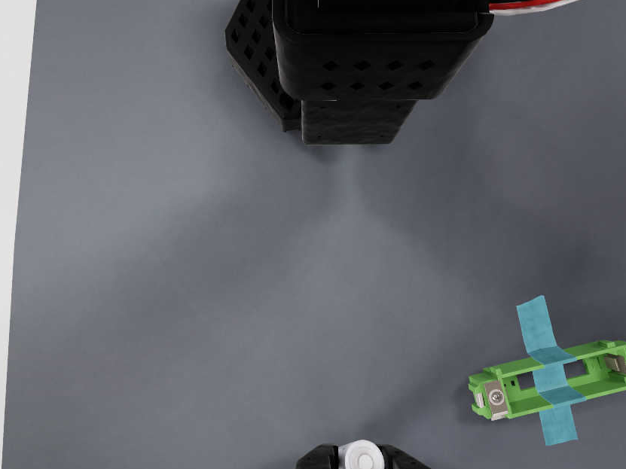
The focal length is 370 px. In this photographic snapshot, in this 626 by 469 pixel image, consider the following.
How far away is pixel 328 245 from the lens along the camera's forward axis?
192 mm

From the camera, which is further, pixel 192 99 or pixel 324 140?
pixel 192 99

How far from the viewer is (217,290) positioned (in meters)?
0.19

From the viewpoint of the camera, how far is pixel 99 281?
186mm

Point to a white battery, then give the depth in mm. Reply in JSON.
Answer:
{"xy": [369, 459], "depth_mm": 131}

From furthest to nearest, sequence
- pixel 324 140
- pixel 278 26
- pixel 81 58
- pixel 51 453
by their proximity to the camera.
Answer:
pixel 81 58, pixel 51 453, pixel 324 140, pixel 278 26

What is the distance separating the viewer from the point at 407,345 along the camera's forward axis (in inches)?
7.36

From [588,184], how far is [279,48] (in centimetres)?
19.1

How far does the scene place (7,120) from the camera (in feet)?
0.65

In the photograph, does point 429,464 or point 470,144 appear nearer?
point 429,464

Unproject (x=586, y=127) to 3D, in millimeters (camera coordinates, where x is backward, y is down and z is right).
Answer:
(-204, -59, 150)

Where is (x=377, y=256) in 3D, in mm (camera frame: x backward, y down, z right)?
(-192, 11, 33)

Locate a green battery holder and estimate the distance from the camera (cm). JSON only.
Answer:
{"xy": [601, 380], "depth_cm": 18.5}

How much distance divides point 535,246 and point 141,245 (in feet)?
0.68

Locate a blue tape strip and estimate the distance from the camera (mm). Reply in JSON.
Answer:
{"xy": [550, 390], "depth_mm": 183}

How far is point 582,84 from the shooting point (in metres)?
0.21

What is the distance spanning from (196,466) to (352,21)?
0.646 ft

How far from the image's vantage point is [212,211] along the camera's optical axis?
192mm

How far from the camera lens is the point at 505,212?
0.20 metres
